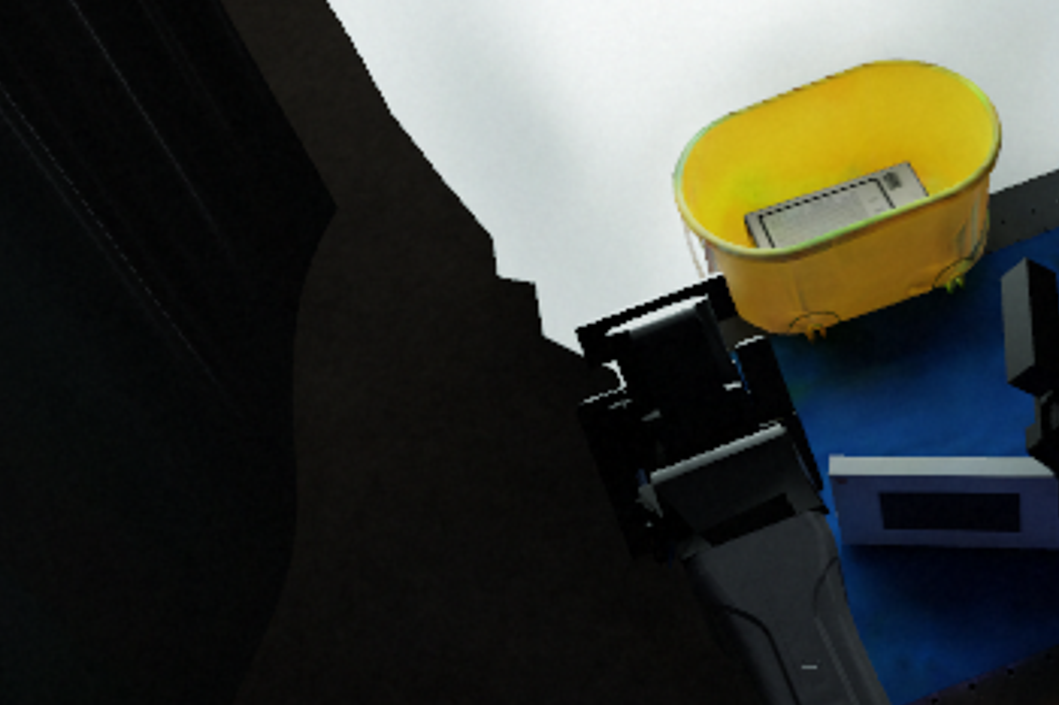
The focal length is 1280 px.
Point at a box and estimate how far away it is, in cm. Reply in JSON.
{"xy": [888, 503], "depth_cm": 99.1}
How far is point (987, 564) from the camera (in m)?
1.005
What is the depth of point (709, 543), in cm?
57.2
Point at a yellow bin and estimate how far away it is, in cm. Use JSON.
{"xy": [891, 246], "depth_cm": 112.8}
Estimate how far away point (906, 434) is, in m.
1.103
